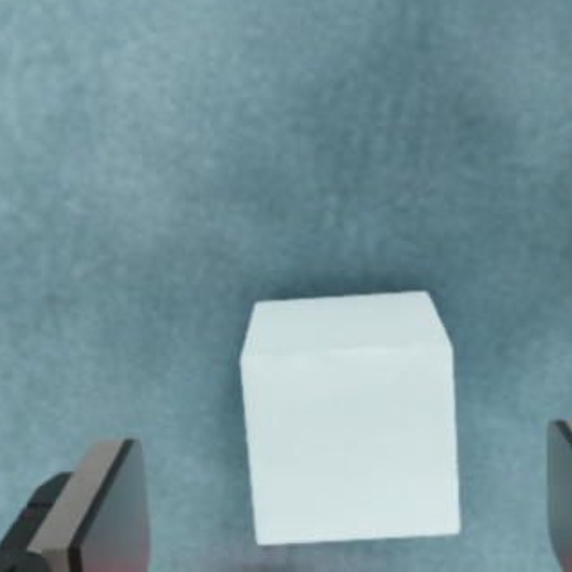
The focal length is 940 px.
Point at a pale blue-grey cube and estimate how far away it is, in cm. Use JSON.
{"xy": [387, 445], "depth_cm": 16.3}
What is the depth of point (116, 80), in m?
0.188
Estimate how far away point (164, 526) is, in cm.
20.7
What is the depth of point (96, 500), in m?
0.126
